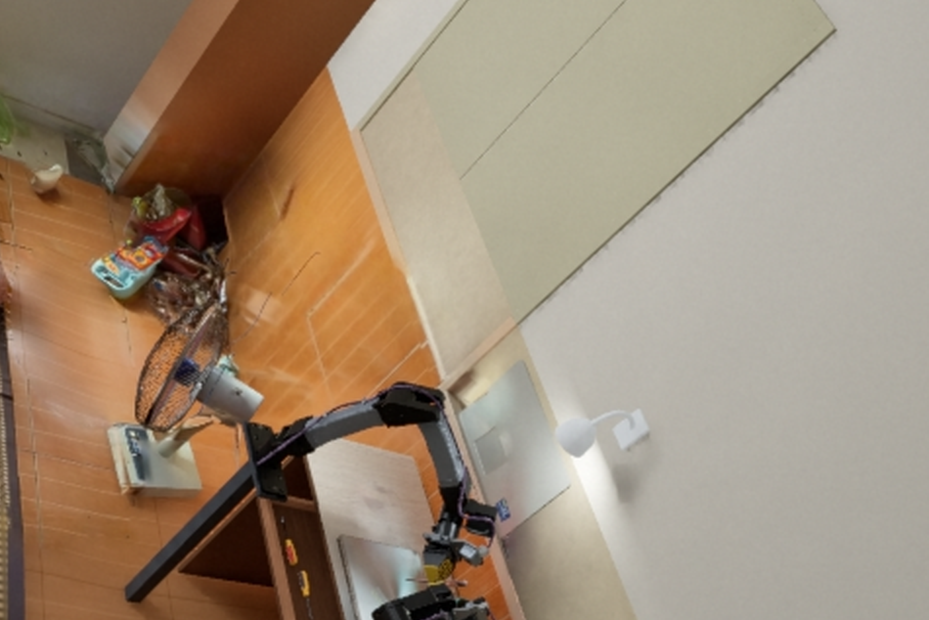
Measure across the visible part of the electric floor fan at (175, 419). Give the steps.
True span ≈ 49.6 cm
Edge pixels: (123, 494), (222, 353)
Apparent span = √((222 - 123)² + (494 - 353)²) = 172 px
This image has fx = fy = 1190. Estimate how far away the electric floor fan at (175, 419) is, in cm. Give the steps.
Depth = focal length × true span / apparent span = 1190 × 49.6 / 172 = 343.2 cm
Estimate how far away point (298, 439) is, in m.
2.694
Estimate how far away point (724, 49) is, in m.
2.599
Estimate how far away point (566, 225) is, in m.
2.885
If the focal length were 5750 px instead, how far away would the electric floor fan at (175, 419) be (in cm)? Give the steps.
Depth = focal length × true span / apparent span = 5750 × 49.6 / 172 = 1658.1 cm
